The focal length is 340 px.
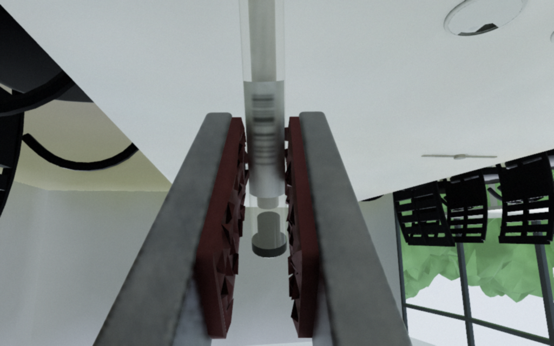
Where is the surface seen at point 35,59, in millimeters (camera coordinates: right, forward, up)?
(-608, 848, 287)

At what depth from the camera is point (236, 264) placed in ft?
0.176

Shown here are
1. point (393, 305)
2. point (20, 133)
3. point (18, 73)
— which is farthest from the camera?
point (20, 133)

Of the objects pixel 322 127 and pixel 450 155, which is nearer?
pixel 322 127

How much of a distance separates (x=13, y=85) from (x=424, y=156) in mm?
1172

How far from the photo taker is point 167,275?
0.035m

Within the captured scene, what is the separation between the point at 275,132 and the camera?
0.237ft

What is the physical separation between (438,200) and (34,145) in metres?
1.794

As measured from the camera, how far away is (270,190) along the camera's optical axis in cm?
7.7

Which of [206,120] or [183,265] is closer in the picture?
[183,265]

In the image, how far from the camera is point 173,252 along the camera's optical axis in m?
0.038

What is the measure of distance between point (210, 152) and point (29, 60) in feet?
3.431

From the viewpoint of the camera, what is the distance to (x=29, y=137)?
1.111 meters

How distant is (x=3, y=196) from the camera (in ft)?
3.352

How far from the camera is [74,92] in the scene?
104.0cm

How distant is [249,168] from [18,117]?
1.292 meters

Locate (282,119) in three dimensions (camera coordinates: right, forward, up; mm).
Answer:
(1, 73, 12)
